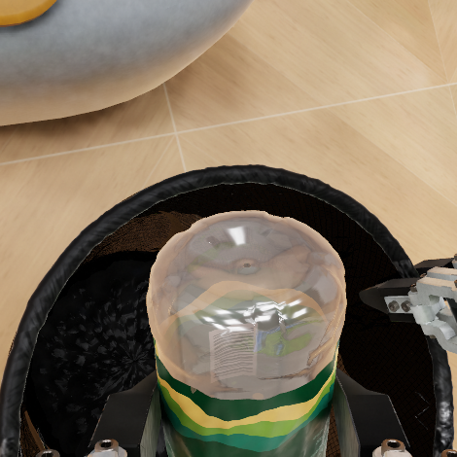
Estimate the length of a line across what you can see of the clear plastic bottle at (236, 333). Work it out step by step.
Actual size: about 5.0 cm
Opposite edges: (151, 333), (341, 333)
Size in pixels = 341 - 151 = 190 px
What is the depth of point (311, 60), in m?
0.787
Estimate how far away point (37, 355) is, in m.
0.484
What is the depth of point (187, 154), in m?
0.715
